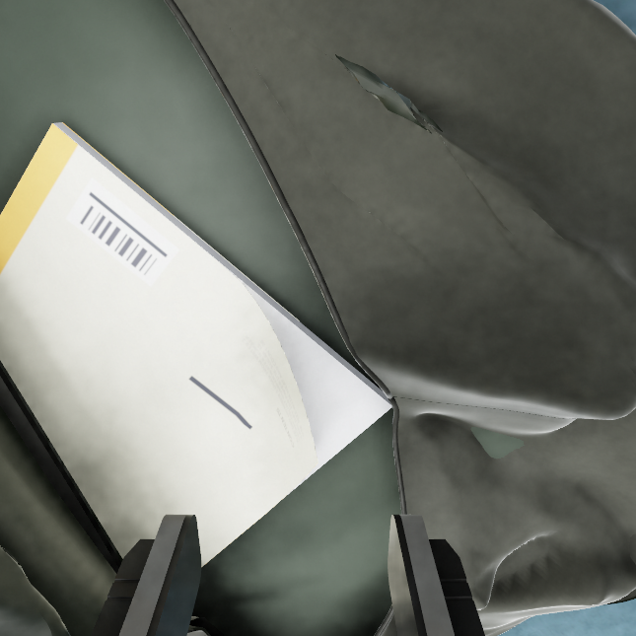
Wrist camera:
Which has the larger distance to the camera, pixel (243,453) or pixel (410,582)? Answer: pixel (243,453)
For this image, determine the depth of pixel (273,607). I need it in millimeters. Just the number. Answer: 244
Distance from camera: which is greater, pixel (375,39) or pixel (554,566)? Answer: pixel (554,566)
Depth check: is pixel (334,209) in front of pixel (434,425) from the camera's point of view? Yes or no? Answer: Yes
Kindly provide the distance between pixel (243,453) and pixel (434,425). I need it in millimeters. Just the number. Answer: 74
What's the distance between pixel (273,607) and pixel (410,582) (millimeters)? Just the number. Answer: 167
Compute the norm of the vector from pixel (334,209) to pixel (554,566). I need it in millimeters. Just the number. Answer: 165
